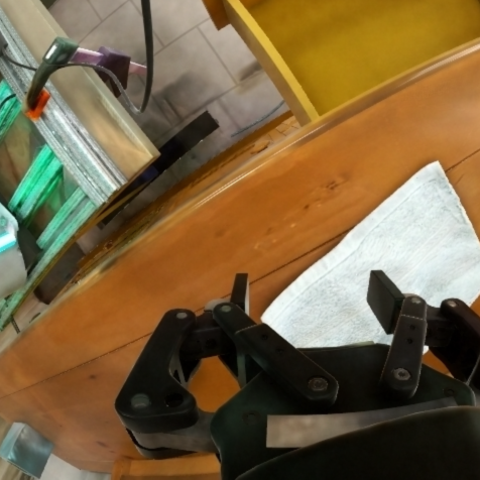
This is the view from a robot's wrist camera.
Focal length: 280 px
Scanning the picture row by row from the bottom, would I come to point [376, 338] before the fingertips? yes
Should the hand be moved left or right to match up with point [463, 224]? right
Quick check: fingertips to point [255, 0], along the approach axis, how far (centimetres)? about 25.1 centimetres
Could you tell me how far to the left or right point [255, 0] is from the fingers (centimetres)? left by 4.1 centimetres
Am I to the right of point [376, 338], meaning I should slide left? no
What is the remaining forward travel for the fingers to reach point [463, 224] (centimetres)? about 5.5 centimetres
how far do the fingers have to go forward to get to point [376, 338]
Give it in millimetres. about 71 millimetres
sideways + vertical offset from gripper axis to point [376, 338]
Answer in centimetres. right by 9.5 centimetres, down by 10.6 centimetres
